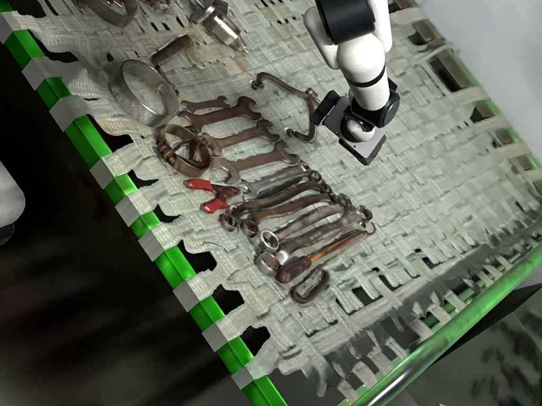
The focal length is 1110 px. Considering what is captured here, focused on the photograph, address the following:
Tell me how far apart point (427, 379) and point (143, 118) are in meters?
1.226

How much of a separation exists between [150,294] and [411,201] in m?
0.607

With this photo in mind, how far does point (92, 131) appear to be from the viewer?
5.696 feet

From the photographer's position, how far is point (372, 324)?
6.374 ft

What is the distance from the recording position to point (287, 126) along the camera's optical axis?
2.211m

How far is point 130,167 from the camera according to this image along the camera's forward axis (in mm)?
1745

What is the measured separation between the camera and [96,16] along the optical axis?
2.018 metres

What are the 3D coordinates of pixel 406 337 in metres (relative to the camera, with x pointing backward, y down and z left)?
(-2.954, 0.358, -0.360)

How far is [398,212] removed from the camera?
7.392 ft

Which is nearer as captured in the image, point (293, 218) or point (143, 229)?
point (143, 229)

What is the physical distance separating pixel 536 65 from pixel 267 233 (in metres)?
1.102

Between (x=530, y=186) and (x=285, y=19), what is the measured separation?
2.788 ft

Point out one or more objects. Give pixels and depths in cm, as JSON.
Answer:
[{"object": "ring spanner", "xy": [303, 203], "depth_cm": 205.0}, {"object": "large metal ring", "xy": [150, 77], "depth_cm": 199.5}, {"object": "brown metal clamp ring", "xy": [174, 160], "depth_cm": 186.6}, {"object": "maroon handled screwdriver", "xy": [295, 270], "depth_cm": 188.5}, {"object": "red handled pliers", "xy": [197, 184], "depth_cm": 188.7}]

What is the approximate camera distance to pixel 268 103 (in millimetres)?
2222

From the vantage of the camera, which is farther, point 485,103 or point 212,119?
point 485,103

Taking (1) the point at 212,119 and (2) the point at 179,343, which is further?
(2) the point at 179,343

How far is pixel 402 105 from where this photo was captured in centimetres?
251.9

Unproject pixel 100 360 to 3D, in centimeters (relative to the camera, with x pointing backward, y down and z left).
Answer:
(-223.5, 31.9, 34.4)
